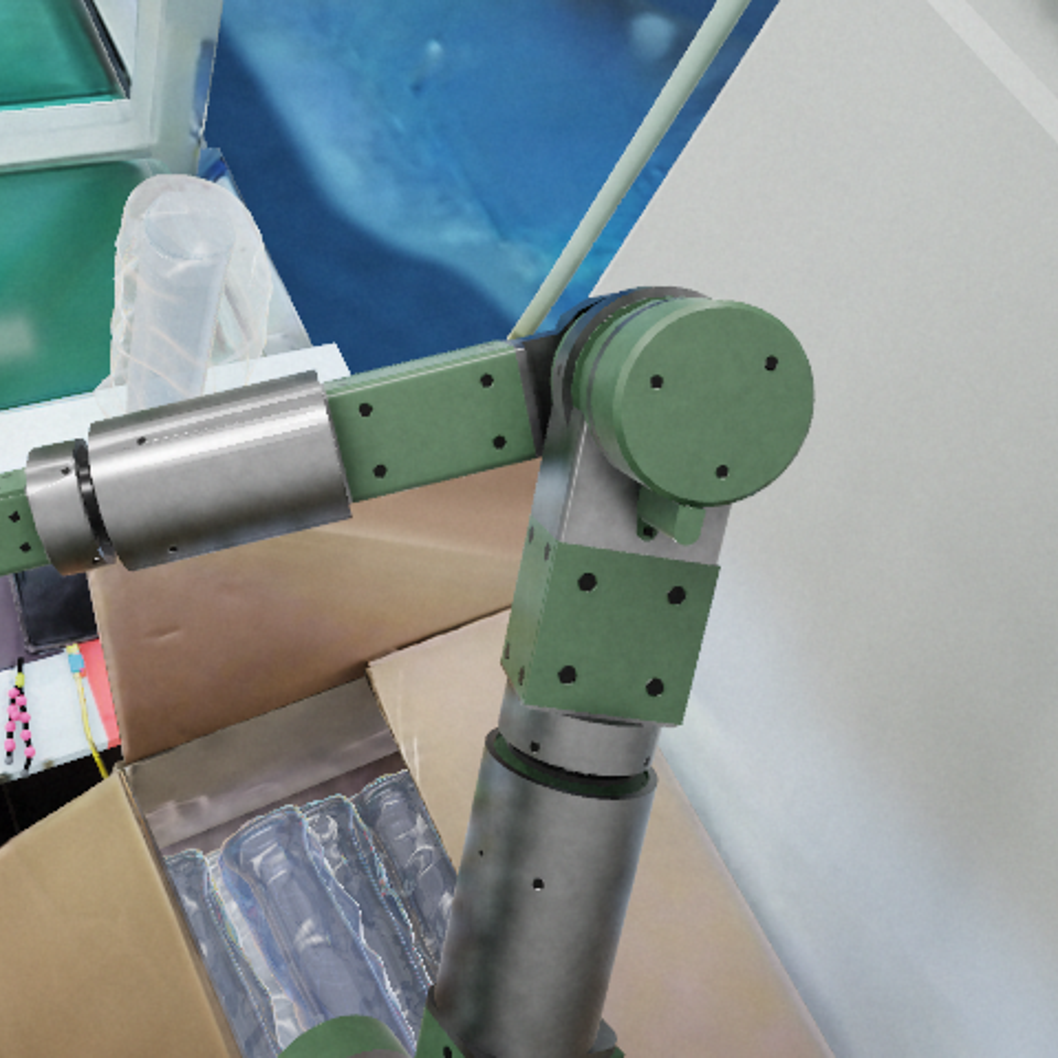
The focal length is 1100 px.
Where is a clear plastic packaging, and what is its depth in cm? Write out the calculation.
Location: (296, 926)
Endpoints: (269, 971), (361, 923)
Size in the image = sqrt((361 - 269)^2 + (971 - 923)^2) = 104 px
Real size: about 8.5 cm
Distance from the camera = focal length * real size / size in the image = 1100 * 8.5 / 104 = 89.9 cm
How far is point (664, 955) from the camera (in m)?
0.765
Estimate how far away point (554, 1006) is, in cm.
40.4
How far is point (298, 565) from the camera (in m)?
0.694
